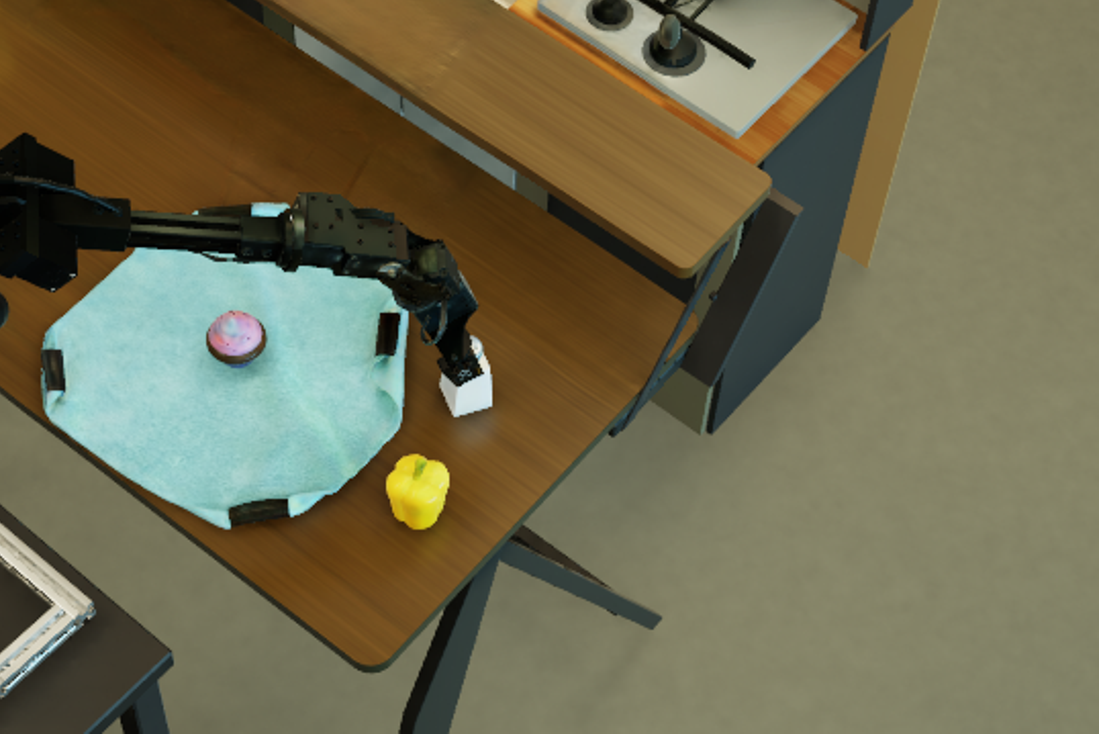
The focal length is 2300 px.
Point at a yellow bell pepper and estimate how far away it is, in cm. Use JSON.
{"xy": [409, 481], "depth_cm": 182.6}
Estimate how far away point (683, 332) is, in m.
1.976
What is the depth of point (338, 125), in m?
2.096
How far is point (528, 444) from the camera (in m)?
1.909
